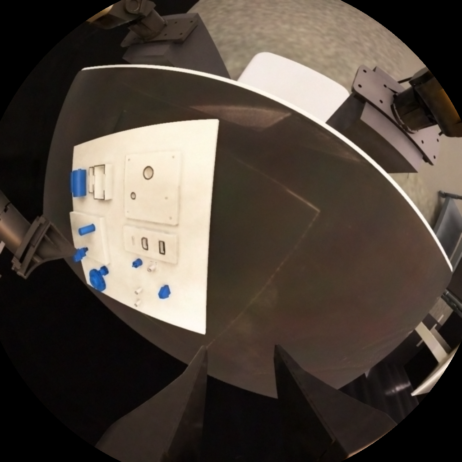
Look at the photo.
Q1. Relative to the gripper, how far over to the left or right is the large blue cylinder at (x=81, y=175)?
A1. 32 centimeters to the left.

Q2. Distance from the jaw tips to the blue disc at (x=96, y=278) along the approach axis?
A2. About 26 centimeters.

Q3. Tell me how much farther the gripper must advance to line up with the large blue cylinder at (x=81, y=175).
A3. About 16 centimeters.

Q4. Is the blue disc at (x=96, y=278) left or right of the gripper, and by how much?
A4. 34 centimeters to the left.

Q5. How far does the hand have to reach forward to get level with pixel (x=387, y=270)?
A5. About 13 centimeters.

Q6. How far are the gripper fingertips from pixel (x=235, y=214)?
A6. About 19 centimeters.

